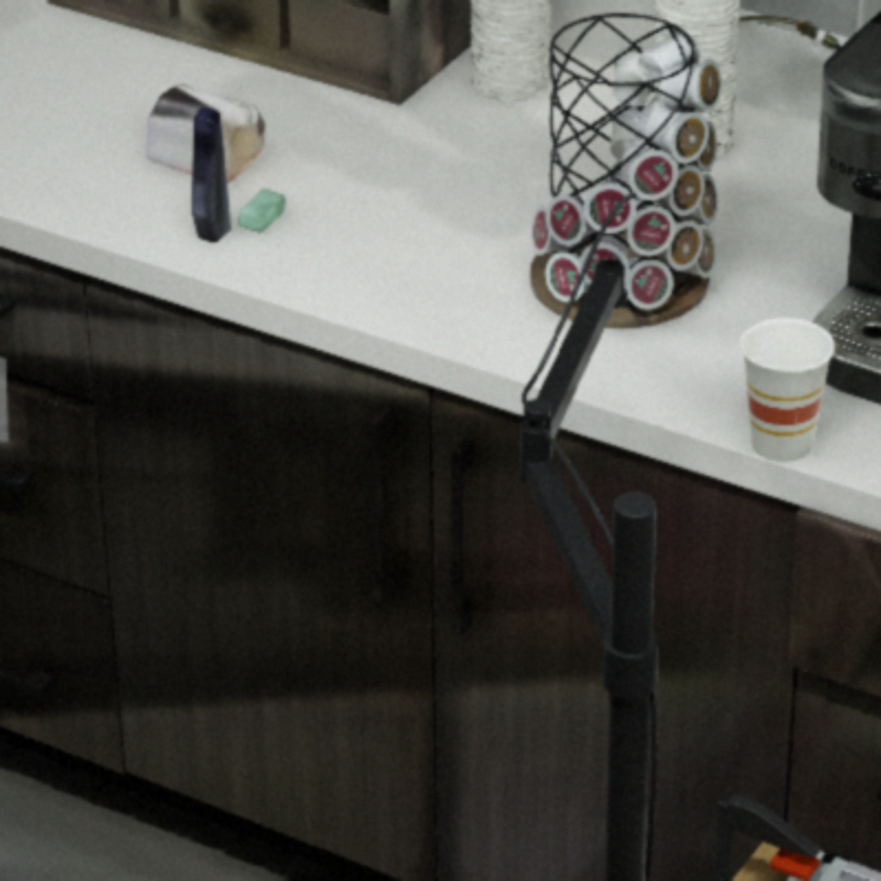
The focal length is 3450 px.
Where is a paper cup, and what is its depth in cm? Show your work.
Location: (791, 388)
Edge pixels: (787, 319), (787, 461)
Span in pixels = 461 - 319 = 142 px
Real span ≈ 13.4 cm
Distance = focal length × real span / span in pixels = 3450 × 13.4 / 142 = 325.6 cm
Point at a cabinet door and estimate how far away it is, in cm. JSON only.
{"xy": [320, 611], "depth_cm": 369.1}
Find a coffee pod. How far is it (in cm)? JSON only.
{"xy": [699, 84], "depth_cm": 333.3}
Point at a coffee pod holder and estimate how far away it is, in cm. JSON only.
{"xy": [560, 219], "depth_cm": 339.3}
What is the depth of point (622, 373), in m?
3.377
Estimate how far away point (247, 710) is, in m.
3.834
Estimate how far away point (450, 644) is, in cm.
361.9
